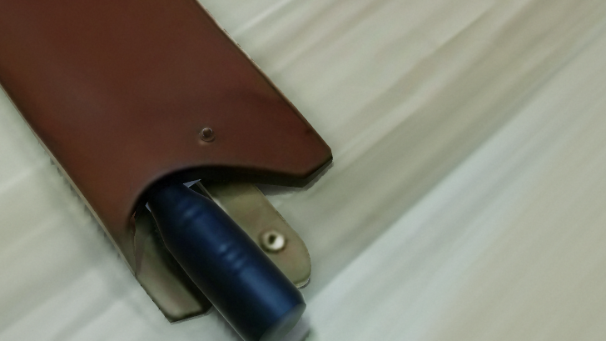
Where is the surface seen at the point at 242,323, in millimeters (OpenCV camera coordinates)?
(-25, 64, 357)

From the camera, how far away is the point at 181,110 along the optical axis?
413 mm

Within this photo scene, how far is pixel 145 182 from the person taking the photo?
0.382 m

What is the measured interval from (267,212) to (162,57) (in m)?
0.101

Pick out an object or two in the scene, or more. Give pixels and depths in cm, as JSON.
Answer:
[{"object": "brown leather blade guard", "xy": [104, 133], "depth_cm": 40.2}, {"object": "cleaver", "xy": [195, 246], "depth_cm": 36.9}]

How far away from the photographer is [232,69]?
1.459 ft

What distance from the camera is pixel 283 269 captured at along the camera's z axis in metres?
0.394

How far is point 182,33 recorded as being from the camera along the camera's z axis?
0.456 meters

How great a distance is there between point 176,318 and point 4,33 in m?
0.185

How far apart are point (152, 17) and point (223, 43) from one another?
0.041 m

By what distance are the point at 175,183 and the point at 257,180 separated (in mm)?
41

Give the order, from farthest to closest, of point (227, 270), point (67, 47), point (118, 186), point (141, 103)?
1. point (67, 47)
2. point (141, 103)
3. point (118, 186)
4. point (227, 270)

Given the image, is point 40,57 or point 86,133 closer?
point 86,133

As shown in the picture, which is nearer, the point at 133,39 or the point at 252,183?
the point at 252,183

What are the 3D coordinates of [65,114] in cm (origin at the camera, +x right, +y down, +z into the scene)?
(-11.7, -2.7, 41.6)

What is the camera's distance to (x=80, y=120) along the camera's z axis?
0.411 meters

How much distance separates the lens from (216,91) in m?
0.429

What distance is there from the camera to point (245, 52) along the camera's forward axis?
45.6cm
